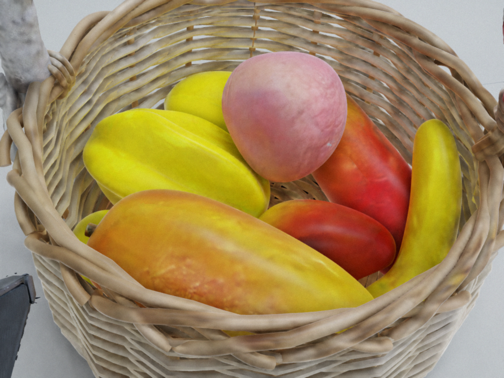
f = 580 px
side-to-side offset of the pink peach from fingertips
Estimate: 1.3 centimeters to the right.
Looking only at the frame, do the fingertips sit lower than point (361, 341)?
No.
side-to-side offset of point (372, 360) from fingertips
Estimate: 3.8 centimeters to the right.
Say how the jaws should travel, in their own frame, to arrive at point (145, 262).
You'd move 4.0 centimeters to the left, 5.9 centimeters down and 8.9 centimeters forward.
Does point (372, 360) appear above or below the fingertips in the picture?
Point (372, 360) appears below the fingertips in the picture.
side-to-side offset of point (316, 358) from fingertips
Estimate: 1.8 centimeters to the right.
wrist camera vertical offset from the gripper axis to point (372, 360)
It's 7.8 centimeters down.
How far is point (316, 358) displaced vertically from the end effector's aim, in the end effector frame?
6.4 centimeters down in the wrist view.
